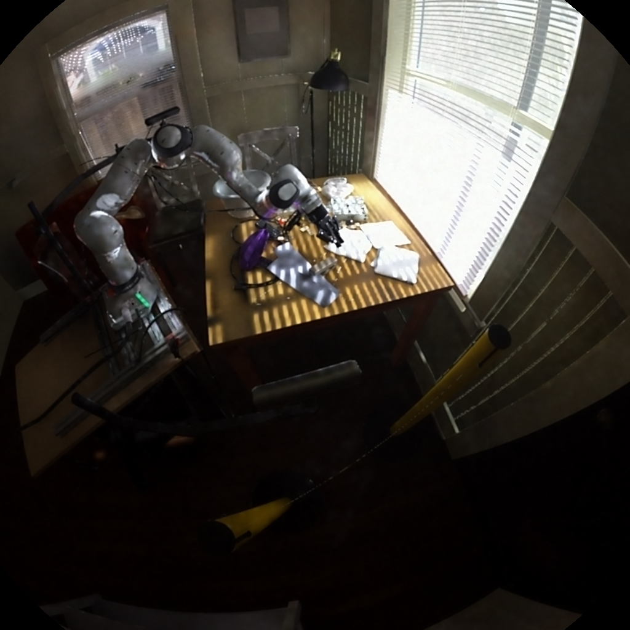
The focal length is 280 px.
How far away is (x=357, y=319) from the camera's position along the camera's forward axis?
1764 mm

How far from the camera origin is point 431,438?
1.313 meters

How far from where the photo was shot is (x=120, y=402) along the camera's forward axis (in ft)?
2.328

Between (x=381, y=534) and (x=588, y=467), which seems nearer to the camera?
(x=588, y=467)

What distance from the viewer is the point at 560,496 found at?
519 millimetres

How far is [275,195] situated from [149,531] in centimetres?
174.3

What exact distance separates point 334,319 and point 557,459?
91.5 cm

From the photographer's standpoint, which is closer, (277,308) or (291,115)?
(277,308)

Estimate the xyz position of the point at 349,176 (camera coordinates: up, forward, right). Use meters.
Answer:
(0.785, 1.433, 0.198)

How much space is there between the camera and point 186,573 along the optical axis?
34.32 inches

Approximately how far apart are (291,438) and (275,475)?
0.701 feet

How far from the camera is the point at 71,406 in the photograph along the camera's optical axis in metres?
0.677

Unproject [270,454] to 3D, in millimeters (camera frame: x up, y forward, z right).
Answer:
(-719, 1294, -230)

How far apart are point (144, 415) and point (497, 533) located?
6.194ft

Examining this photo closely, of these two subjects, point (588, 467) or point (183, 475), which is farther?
point (183, 475)

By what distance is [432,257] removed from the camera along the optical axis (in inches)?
41.23

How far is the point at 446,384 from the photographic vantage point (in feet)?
2.362

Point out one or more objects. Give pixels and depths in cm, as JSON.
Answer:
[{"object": "chair", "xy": [275, 135], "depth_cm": 160.6}, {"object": "folded strip", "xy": [289, 266], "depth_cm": 99.6}, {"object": "white metal napkin holder", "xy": [342, 216], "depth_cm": 116.0}, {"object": "lamp", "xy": [338, 79], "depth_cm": 104.5}]
